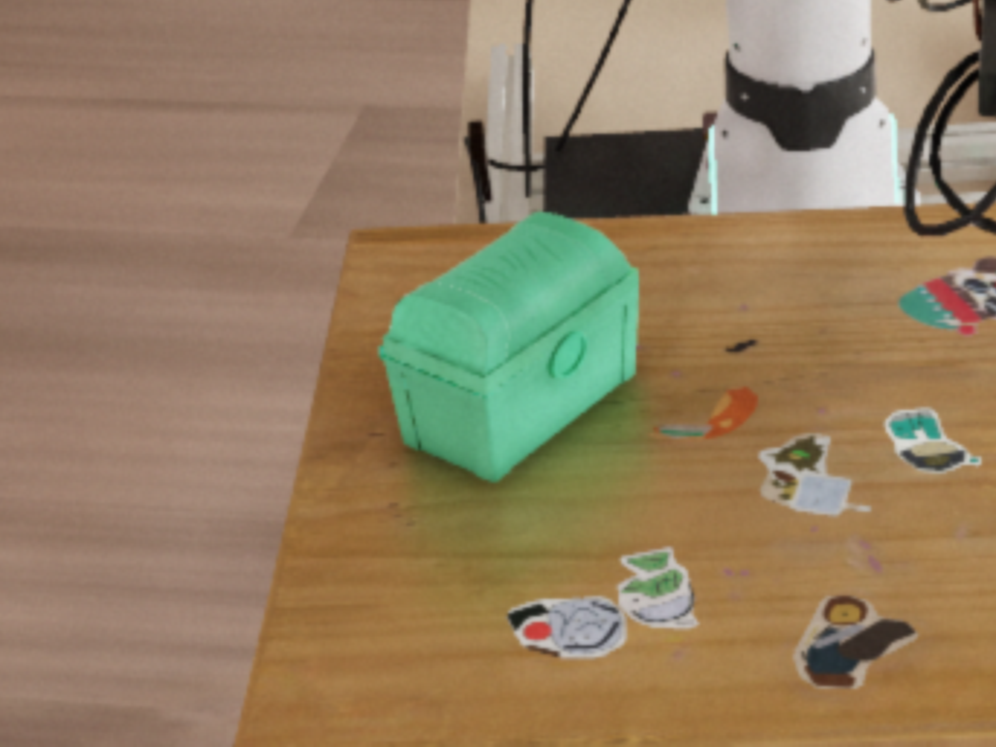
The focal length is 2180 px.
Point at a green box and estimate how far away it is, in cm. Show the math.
Pixel: (532, 318)
Edge pixels: (401, 427), (624, 254)
Span in the image = √((624 − 401)² + (427 − 254)²) = 282 px
True span ≈ 15.8 cm
Distance = focal length × true span ÷ span in the image = 2180 × 15.8 ÷ 282 = 122.1 cm
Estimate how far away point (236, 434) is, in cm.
287.9
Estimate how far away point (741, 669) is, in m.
1.055
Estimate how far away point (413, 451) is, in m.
1.224
